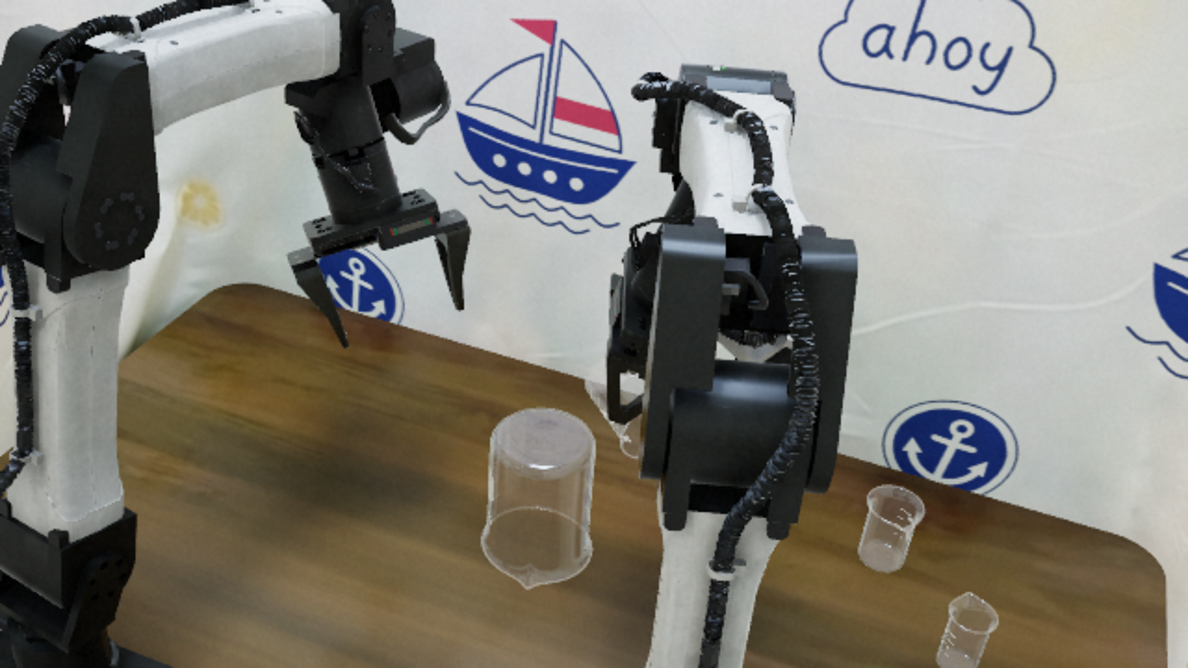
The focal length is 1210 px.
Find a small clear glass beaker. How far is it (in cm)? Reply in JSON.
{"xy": [901, 522], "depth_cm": 107.5}
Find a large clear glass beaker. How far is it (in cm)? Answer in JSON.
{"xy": [557, 539], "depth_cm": 100.5}
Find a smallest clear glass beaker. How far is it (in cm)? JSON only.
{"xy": [964, 631], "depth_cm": 94.5}
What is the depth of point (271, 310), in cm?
133.3
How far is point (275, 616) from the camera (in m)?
0.977
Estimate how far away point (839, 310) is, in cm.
55.5
